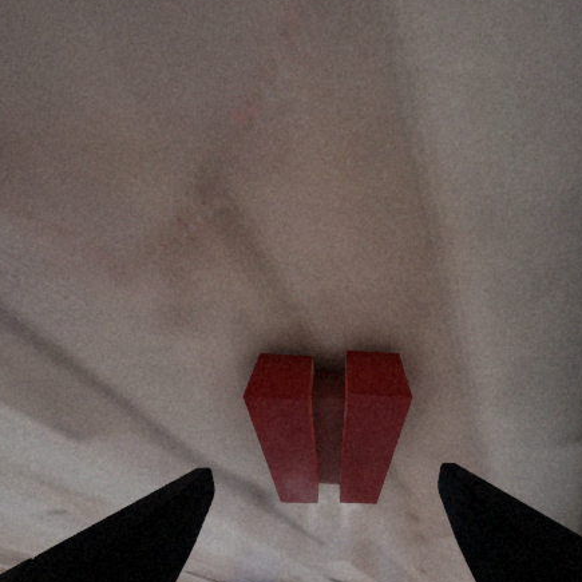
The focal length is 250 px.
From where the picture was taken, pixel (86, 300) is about 8.3 centimetres away.
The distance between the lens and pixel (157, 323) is 8.2 centimetres.
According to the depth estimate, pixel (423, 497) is 10.6 centimetres from the camera.
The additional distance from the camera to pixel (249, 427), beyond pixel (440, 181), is 4.4 centimetres.
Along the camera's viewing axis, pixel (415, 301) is 6.5 centimetres out.
